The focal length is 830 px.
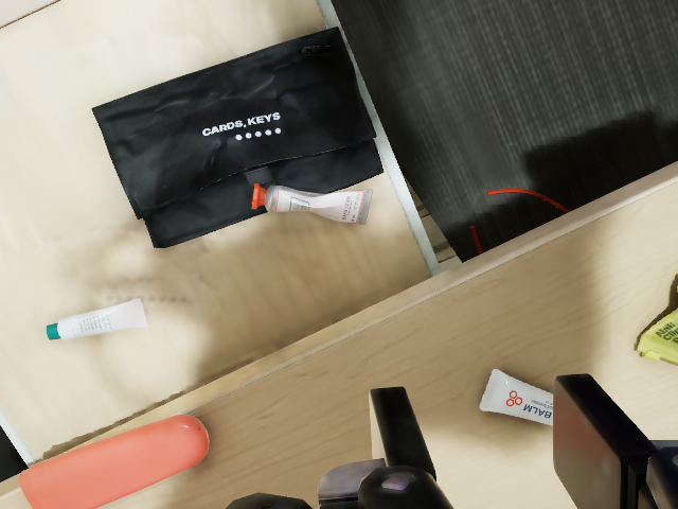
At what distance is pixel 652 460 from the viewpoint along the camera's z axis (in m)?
0.125

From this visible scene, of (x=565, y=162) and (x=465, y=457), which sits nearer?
(x=465, y=457)

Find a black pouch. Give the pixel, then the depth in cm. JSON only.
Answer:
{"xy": [292, 120], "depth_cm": 53.9}

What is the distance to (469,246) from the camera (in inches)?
52.52

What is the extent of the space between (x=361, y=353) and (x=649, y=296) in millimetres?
192

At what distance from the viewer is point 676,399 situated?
0.568 metres

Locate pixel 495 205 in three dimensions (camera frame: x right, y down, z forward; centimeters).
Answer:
(24.8, -7.8, 131.6)

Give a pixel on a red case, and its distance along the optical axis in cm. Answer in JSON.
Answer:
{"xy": [145, 466], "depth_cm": 53.3}

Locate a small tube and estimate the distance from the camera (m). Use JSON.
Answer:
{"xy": [503, 395], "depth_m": 0.545}

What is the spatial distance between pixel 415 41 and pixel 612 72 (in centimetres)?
30.8

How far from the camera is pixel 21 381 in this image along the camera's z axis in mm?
605

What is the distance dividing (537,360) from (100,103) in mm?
336

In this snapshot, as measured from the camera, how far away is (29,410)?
61.3 centimetres

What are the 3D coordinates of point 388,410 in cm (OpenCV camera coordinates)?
(0.9, 2.9, 15.3)

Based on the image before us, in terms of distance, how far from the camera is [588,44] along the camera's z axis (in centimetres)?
124.9

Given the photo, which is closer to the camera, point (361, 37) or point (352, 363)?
point (352, 363)

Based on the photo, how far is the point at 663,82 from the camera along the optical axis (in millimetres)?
1277

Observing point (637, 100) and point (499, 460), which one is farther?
point (637, 100)

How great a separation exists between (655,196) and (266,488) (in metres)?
0.319

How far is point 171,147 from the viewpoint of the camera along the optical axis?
53.8 centimetres
